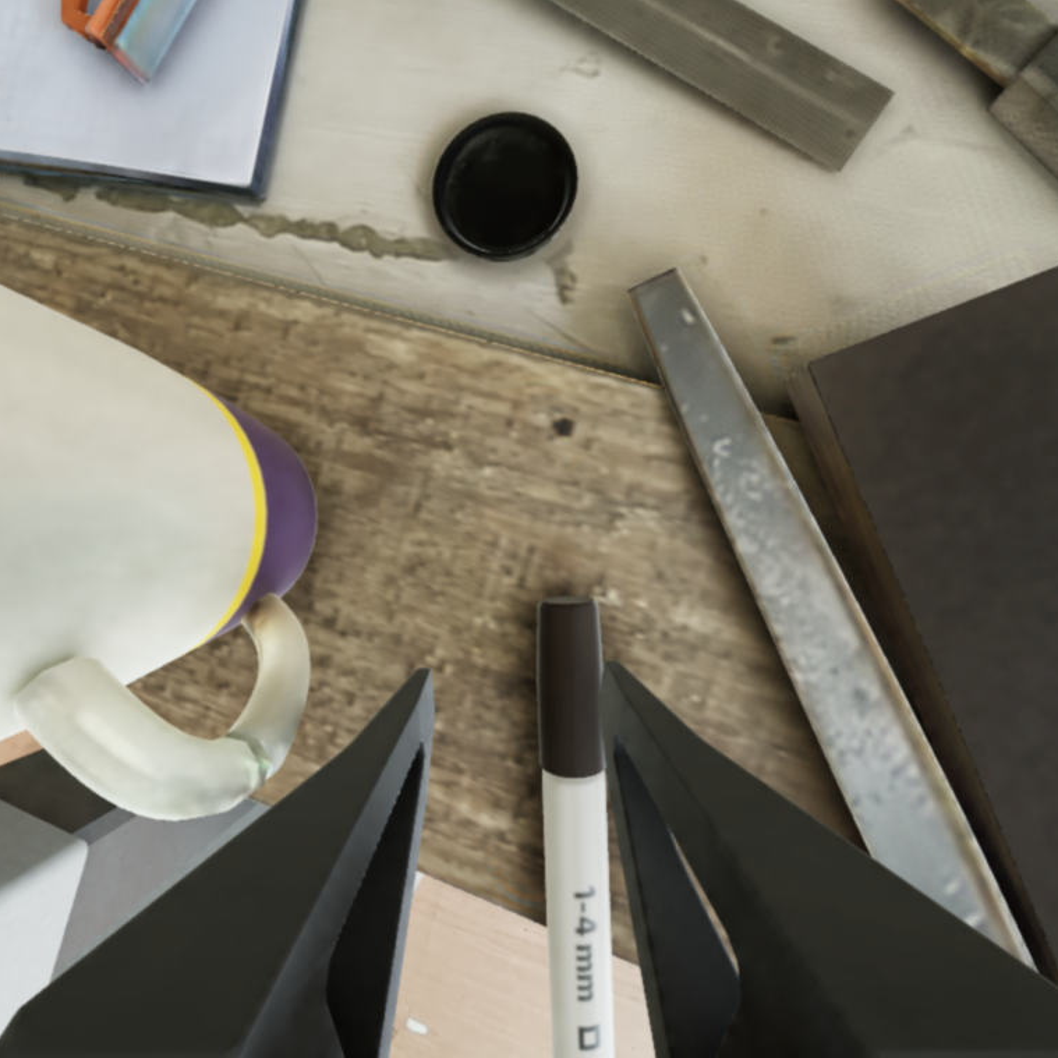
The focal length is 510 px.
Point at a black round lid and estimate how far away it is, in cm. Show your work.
Location: (529, 190)
Edge pixels: (471, 253), (539, 117)
Apparent size = sqrt((539 - 471)**2 + (253 - 117)**2) = 152 px
True size ~ 4.6 cm
Depth = focal length * true size / apparent size = 510 * 4.6 / 152 = 15.4 cm
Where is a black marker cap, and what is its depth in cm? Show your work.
Location: (575, 739)
Edge pixels: (567, 596), (573, 777)
Apparent size = sqrt((573 - 567)**2 + (777 - 596)**2) = 181 px
True size ~ 4.5 cm
Depth = focal length * true size / apparent size = 510 * 4.5 / 181 = 12.7 cm
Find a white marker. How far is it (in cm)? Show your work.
Location: (588, 995)
Edge pixels: (546, 914), (610, 911)
Apparent size = sqrt((610 - 546)**2 + (914 - 911)**2) = 64 px
True size ~ 1.6 cm
Depth = focal length * true size / apparent size = 510 * 1.6 / 64 = 12.8 cm
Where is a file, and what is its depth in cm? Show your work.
Location: (881, 770)
Edge pixels: (780, 656), (863, 615)
Apparent size = sqrt((863 - 780)**2 + (656 - 615)**2) = 93 px
True size ~ 2.2 cm
Depth = focal length * true size / apparent size = 510 * 2.2 / 93 = 12.1 cm
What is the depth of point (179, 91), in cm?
17.8
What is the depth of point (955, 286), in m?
0.145
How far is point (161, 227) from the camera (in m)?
0.186
